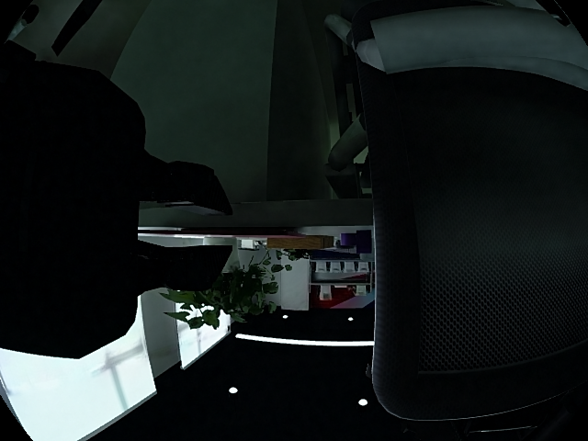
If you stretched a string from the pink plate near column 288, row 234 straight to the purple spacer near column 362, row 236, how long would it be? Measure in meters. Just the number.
0.106
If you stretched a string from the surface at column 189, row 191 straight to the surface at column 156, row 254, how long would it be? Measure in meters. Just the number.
0.047
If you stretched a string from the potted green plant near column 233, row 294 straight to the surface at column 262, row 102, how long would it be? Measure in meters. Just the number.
0.652
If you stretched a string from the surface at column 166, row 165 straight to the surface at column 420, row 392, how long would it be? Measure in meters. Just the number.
0.220
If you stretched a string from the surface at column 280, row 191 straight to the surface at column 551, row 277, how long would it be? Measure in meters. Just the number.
0.313
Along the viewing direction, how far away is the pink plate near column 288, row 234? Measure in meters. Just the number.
0.191
